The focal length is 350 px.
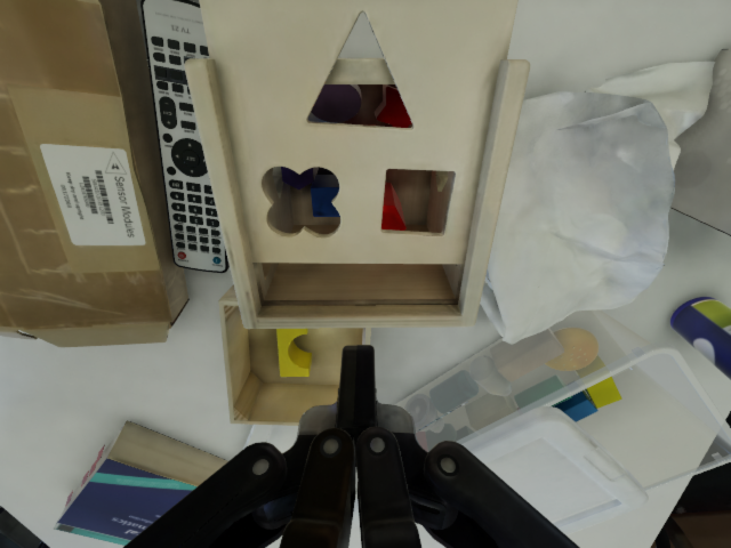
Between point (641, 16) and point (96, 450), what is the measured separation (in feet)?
2.539

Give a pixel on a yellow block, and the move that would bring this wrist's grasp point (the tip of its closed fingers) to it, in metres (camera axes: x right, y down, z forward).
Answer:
[292, 360], offset (-0.070, 0.052, 0.214)

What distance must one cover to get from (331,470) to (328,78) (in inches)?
6.06

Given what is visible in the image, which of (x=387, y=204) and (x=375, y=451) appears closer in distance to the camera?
(x=375, y=451)

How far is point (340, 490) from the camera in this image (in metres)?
0.087

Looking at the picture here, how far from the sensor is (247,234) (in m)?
0.190

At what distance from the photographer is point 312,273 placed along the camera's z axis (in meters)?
0.249

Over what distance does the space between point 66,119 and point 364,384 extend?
265 mm

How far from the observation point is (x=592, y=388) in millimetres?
403

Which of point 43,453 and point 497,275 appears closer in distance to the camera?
point 497,275

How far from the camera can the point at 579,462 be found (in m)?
0.319

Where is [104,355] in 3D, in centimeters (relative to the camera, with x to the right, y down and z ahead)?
(-30.6, 9.6, 41.5)

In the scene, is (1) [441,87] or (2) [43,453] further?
(2) [43,453]

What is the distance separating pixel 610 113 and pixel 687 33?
113 millimetres

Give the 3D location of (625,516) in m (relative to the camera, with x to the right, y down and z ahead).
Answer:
(0.458, 0.428, 0.624)

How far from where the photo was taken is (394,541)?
0.242 ft

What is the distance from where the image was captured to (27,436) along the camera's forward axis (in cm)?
49.3

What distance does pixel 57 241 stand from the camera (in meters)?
0.270
